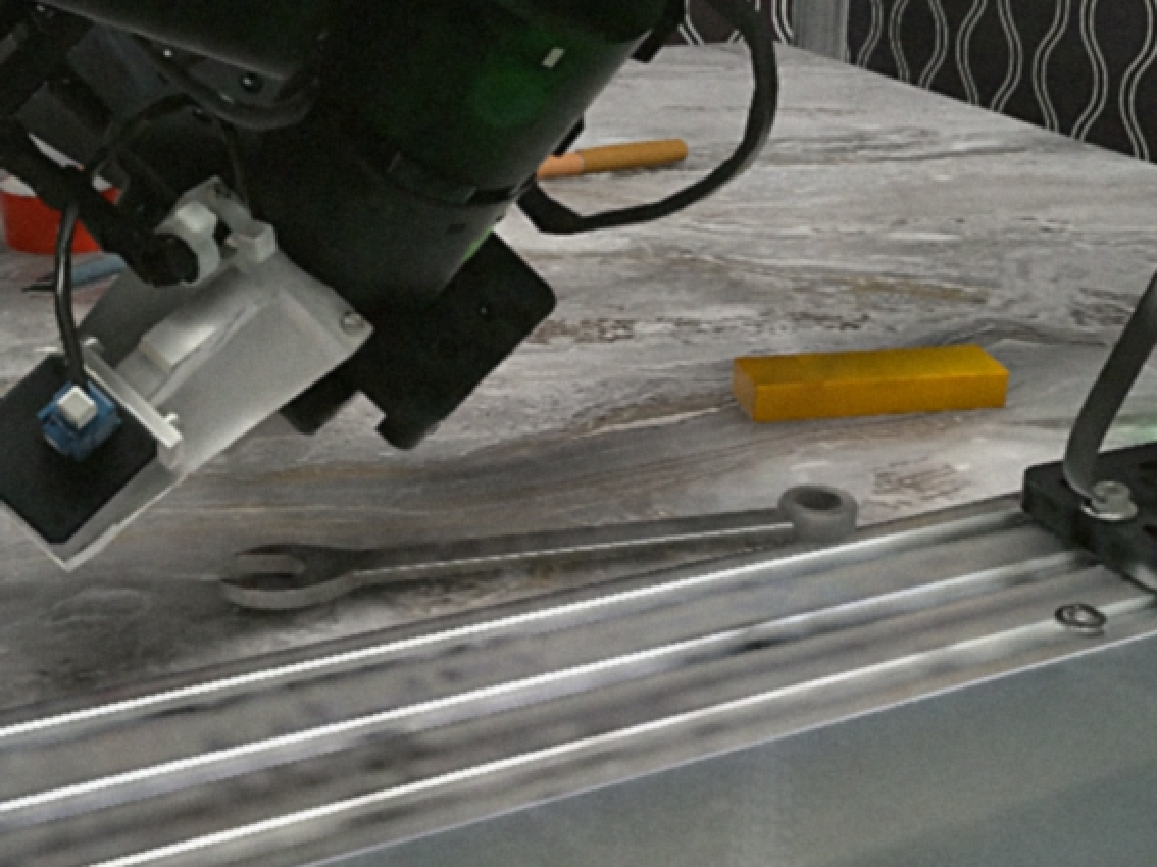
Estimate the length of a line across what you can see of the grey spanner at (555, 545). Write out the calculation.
Real size: about 17.6 cm
Edges: (220, 583), (858, 512)
Size in the image = sqrt((858 - 220)^2 + (583 - 512)^2) = 642 px
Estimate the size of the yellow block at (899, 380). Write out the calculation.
Real size: about 9.4 cm
Edges: (730, 390), (1009, 375)
Size in the image = sqrt((1009 - 730)^2 + (390 - 375)^2) = 279 px
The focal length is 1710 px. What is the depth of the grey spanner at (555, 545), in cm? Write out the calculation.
Depth = focal length * real size / size in the image = 1710 * 17.6 / 642 = 46.9 cm
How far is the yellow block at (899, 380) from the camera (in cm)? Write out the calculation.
Depth = focal length * real size / size in the image = 1710 * 9.4 / 279 = 57.6 cm
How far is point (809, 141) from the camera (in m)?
0.93
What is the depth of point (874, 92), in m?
1.06
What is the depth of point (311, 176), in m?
0.38
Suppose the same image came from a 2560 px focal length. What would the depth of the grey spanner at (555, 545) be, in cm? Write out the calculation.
Depth = focal length * real size / size in the image = 2560 * 17.6 / 642 = 70.2 cm
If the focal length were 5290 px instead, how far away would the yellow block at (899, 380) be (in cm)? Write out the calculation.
Depth = focal length * real size / size in the image = 5290 * 9.4 / 279 = 178.2 cm
